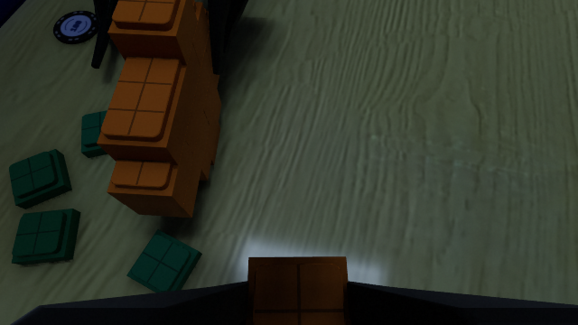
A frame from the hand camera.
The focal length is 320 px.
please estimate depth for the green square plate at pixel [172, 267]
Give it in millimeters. 193 mm
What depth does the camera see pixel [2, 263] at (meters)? 0.21 m
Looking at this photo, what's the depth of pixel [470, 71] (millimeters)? 277 mm
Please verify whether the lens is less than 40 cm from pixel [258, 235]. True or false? true
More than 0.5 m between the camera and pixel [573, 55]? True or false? false
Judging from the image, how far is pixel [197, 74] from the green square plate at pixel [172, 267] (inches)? 5 in
